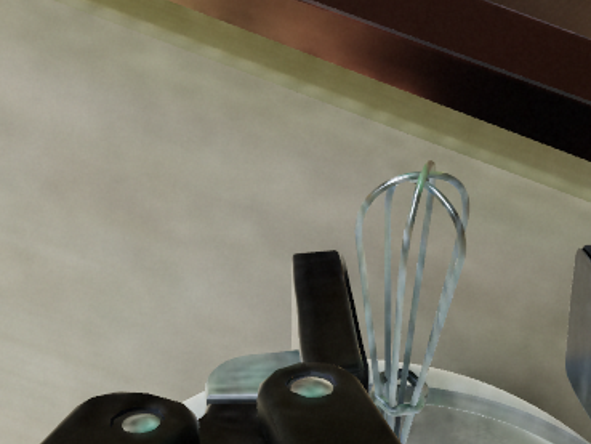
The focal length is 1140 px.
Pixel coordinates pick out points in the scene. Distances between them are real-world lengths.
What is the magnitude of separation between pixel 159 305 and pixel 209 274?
0.53 inches

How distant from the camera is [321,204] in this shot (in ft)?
0.814

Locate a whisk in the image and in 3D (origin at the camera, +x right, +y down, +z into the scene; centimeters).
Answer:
(449, 290), at (2.3, 1.0, 17.2)

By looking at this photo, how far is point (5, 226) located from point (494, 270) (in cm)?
10.8

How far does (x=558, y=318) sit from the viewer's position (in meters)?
0.263

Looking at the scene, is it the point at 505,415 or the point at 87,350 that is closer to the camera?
the point at 505,415

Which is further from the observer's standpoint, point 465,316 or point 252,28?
point 252,28

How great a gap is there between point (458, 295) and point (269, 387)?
0.143 m

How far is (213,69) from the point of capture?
235mm

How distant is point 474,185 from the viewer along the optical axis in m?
0.249

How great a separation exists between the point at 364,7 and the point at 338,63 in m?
0.368

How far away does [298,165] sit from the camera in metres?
0.244

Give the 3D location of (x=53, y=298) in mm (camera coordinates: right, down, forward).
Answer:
(-54, 17, 252)

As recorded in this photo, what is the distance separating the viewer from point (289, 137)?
0.242 metres

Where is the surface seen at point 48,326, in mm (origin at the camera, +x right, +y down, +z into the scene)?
(-55, 23, 254)

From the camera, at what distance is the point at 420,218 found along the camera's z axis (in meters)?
0.251

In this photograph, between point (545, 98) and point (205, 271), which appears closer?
point (205, 271)

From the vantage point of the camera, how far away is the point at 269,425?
117 millimetres
